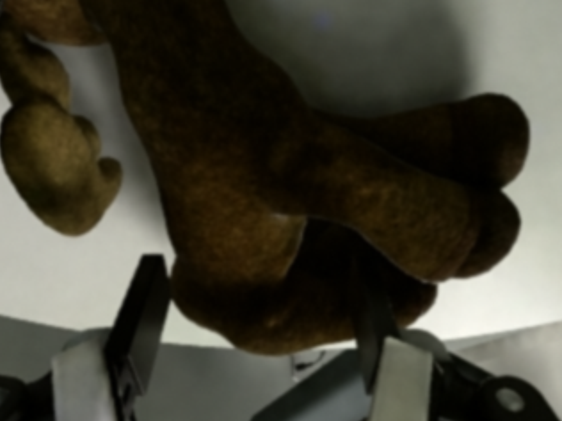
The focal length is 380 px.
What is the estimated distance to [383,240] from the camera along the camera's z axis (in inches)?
4.77

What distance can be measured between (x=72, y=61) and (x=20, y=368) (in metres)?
0.545

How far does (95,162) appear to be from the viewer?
12.3 cm

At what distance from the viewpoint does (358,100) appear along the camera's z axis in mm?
148

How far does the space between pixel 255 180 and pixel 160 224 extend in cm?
8.7

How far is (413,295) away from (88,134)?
0.138 metres

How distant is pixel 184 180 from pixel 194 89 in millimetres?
27

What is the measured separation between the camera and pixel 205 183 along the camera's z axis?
11.1 cm

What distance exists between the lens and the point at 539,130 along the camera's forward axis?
158 millimetres

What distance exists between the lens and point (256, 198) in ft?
0.374

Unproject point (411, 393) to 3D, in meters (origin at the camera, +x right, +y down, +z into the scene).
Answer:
(0.026, 0.037, 0.078)

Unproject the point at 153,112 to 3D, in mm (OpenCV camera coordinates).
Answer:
(-34, -26, 101)

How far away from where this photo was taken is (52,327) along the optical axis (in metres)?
0.579

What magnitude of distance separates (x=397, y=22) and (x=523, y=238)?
5.03 inches

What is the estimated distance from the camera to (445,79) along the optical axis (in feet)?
0.474

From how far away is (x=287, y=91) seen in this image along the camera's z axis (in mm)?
109

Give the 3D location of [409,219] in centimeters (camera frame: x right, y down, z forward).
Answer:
(3.8, 0.3, 11.4)
